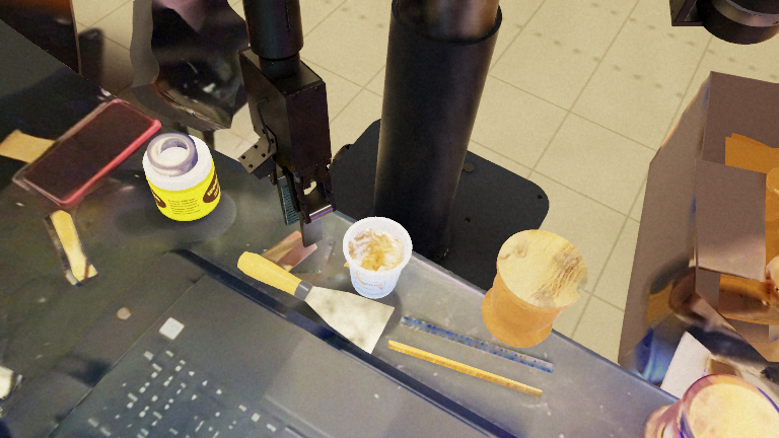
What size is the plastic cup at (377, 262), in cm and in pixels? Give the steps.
Actual span ≈ 9.4 cm
Edges: (377, 216), (377, 297)
Span in the image = 297 - 216 = 81 px
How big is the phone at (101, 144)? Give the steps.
Actual span ≈ 16.9 cm
Edges: (43, 194), (142, 110)
Span in the image = √((142 - 43)² + (194 - 110)²) = 130 px
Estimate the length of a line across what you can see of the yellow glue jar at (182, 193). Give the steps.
Actual span ≈ 7.5 cm
Edges: (156, 202), (218, 183)
Span in the image = √((218 - 156)² + (202 - 183)²) = 65 px
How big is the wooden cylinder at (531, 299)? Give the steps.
Actual span ≈ 13.6 cm
Edges: (516, 346), (554, 233)
Span in the image = √((554 - 516)² + (346 - 233)²) = 119 px
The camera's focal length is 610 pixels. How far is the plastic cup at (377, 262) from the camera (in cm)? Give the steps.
Depth = focal length · actual span / span in the image = 610 · 9.4 / 81 = 70.8 cm
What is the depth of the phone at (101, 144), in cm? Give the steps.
Depth = focal length · actual span / span in the image = 610 · 16.9 / 130 = 79.3 cm
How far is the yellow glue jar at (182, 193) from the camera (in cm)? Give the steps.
Depth = focal length · actual span / span in the image = 610 · 7.5 / 65 = 70.4 cm
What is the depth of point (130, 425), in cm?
58.2
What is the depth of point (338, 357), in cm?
63.6
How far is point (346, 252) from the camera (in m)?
0.650
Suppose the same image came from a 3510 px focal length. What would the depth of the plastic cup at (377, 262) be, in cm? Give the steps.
Depth = focal length · actual span / span in the image = 3510 · 9.4 / 81 = 407.3 cm
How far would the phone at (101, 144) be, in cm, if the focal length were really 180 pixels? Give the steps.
Depth = focal length · actual span / span in the image = 180 · 16.9 / 130 = 23.4 cm
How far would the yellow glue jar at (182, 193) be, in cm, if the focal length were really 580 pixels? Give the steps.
Depth = focal length · actual span / span in the image = 580 · 7.5 / 65 = 66.9 cm
